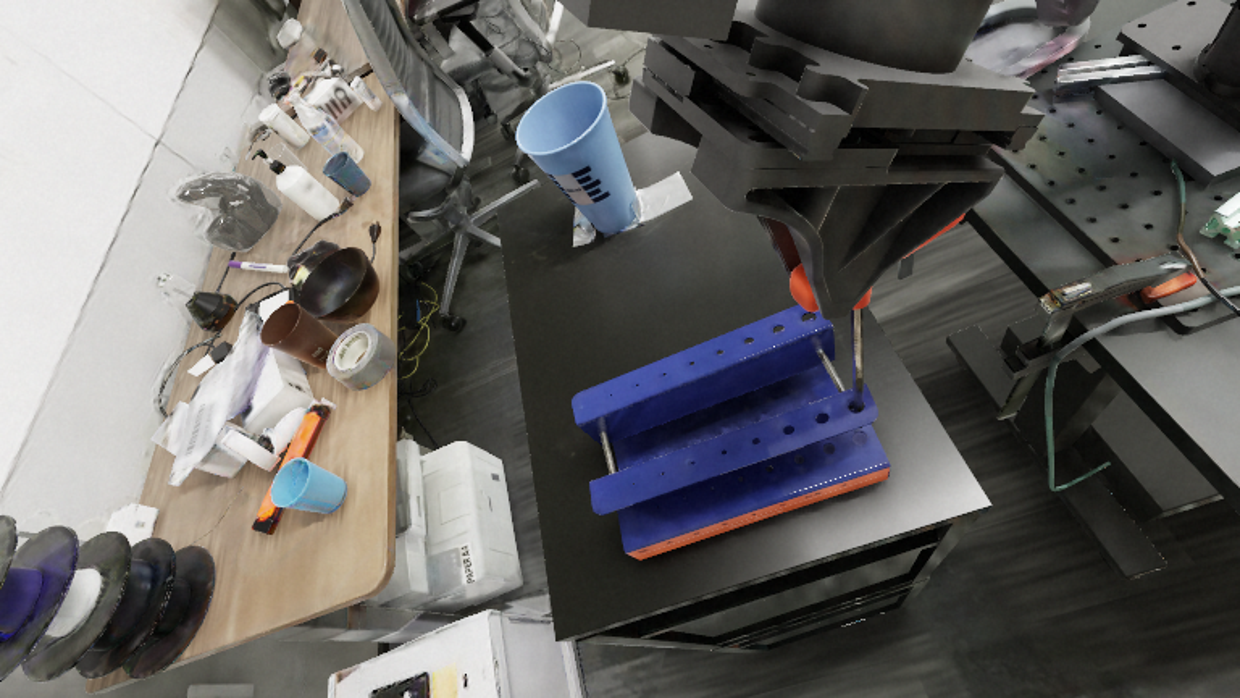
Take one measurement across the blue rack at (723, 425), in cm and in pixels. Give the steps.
Real size ≈ 13.1 cm
Edge pixels: (697, 344), (755, 521)
Size in the image = √((755 − 697)² + (521 − 344)²) = 186 px
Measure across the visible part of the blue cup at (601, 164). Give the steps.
Real size ≈ 15.5 cm
Edge pixels: (559, 87), (636, 227)
Size in the image = √((636 − 559)² + (227 − 87)²) = 160 px
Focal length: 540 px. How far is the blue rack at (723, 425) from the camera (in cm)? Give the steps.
Distance = focal length × real size ÷ size in the image = 540 × 13.1 ÷ 186 = 38.0 cm
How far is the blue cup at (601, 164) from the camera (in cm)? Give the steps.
Distance = focal length × real size ÷ size in the image = 540 × 15.5 ÷ 160 = 52.3 cm
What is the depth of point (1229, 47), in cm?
41.6
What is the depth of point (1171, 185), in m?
0.45
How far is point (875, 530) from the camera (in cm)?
36.5
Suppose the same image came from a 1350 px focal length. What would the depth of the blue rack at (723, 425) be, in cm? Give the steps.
Distance = focal length × real size ÷ size in the image = 1350 × 13.1 ÷ 186 = 95.1 cm
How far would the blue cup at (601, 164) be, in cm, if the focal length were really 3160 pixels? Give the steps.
Distance = focal length × real size ÷ size in the image = 3160 × 15.5 ÷ 160 = 306.1 cm
